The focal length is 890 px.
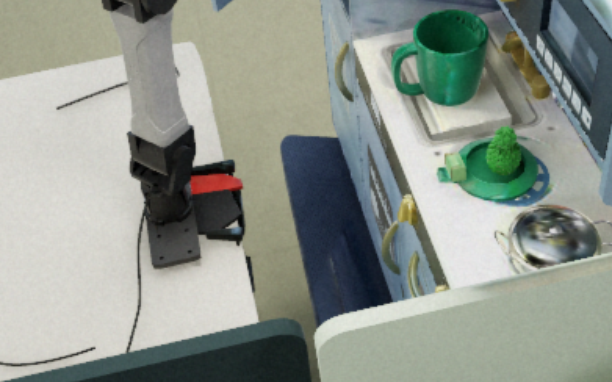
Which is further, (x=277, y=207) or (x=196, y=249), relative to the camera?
(x=277, y=207)

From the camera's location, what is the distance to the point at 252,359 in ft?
3.023

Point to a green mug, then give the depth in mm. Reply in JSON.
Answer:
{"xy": [450, 64], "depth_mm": 1128}

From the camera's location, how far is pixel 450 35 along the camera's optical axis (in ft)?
3.952

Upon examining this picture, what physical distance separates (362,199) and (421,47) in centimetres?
51.3

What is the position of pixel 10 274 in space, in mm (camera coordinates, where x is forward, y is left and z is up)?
(1272, 421, -119)

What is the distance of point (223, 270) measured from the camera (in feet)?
4.068

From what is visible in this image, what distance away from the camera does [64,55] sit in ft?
9.290

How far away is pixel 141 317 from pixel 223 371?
0.305 metres

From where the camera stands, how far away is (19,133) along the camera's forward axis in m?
1.472

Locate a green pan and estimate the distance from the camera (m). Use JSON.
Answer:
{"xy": [475, 177], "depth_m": 1.080}

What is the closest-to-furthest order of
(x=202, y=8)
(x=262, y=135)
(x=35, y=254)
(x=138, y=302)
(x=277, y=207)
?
1. (x=138, y=302)
2. (x=35, y=254)
3. (x=277, y=207)
4. (x=262, y=135)
5. (x=202, y=8)

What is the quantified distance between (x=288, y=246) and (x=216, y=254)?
0.965 metres

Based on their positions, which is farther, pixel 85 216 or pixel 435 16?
pixel 85 216

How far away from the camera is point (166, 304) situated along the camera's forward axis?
1.210 meters

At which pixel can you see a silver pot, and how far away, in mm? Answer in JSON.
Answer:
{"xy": [514, 257], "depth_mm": 991}

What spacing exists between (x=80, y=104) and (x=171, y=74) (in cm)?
41.6

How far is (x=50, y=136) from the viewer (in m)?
1.459

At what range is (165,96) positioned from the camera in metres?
1.154

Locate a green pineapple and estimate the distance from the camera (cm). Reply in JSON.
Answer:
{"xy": [503, 163], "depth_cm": 106.5}

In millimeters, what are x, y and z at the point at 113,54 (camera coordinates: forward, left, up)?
(2813, 612, 436)

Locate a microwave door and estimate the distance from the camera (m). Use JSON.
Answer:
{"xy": [536, 5], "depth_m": 0.884}
